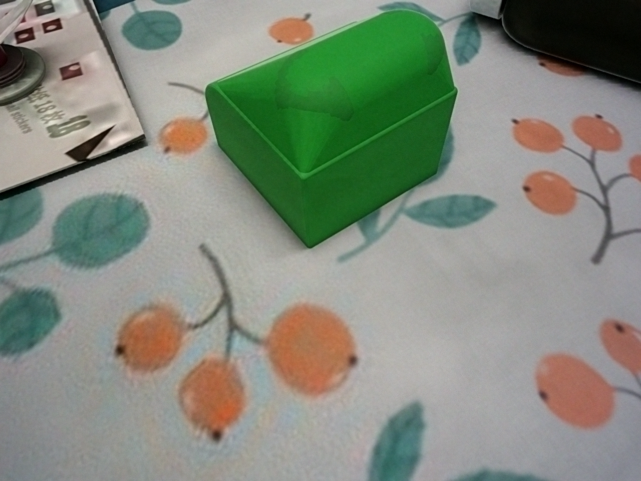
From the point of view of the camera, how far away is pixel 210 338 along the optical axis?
145 mm

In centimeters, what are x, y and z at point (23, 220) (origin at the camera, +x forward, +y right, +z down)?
(17.0, -11.3, -0.8)

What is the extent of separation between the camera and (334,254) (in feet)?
0.53

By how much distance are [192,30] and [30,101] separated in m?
0.09

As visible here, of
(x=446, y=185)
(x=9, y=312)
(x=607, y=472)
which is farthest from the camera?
(x=446, y=185)

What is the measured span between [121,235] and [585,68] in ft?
0.75

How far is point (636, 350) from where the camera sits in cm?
14.4

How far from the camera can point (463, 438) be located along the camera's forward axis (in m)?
0.13

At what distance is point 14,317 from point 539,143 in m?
0.21

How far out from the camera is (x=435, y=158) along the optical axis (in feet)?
0.57

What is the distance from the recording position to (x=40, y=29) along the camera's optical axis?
0.750 feet

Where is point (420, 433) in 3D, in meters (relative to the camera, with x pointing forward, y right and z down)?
(0.130, 0.029, 0.056)

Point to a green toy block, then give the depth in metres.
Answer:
(374, 77), 0.128 metres

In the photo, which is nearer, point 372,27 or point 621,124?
point 372,27

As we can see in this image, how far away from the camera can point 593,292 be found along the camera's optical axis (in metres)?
0.15

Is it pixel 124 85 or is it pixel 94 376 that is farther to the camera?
pixel 124 85

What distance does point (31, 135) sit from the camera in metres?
0.19

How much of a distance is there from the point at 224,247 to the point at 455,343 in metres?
0.09
